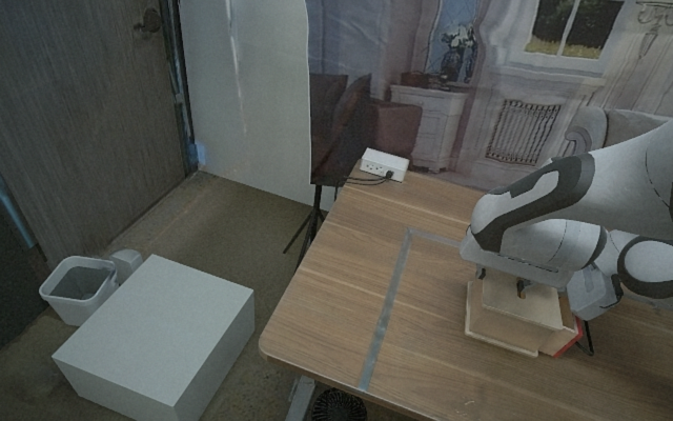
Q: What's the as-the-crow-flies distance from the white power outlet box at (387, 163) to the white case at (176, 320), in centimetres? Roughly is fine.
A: 93
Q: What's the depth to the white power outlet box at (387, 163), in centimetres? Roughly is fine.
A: 119
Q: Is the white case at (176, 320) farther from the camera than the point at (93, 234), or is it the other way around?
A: point at (93, 234)
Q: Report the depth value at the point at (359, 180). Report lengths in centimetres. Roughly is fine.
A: 119
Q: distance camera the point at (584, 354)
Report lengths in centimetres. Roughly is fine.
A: 82
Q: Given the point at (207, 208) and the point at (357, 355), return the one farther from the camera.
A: point at (207, 208)
